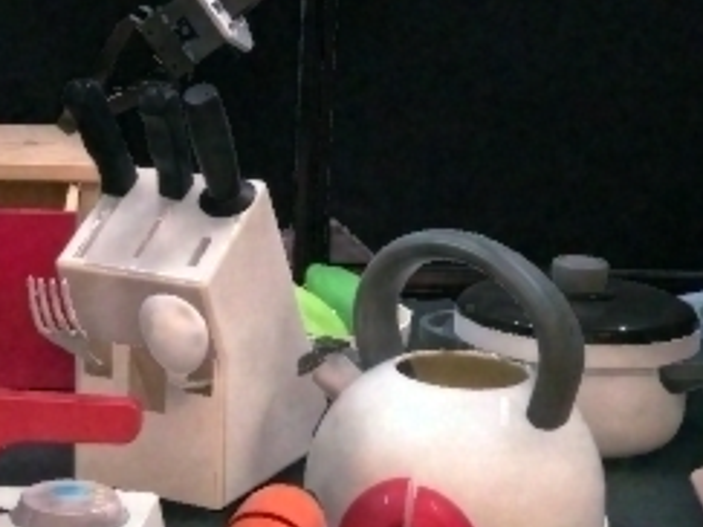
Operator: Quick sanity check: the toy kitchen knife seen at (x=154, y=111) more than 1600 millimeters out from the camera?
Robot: No.
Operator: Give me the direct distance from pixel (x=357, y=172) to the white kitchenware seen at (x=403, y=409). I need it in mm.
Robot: It comes to 464 millimeters.
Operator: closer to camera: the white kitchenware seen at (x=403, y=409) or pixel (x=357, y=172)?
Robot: That's the white kitchenware seen at (x=403, y=409).
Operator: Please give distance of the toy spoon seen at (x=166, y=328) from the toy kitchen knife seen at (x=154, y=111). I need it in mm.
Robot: About 84 millimeters.
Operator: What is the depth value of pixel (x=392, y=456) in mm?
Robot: Somewhere near 632 millimeters.
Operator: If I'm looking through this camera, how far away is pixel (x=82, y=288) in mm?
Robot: About 673 millimeters.
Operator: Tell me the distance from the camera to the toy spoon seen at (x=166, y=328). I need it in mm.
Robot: That's 643 millimeters.
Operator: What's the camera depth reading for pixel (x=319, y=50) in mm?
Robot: Roughly 1052 millimeters.
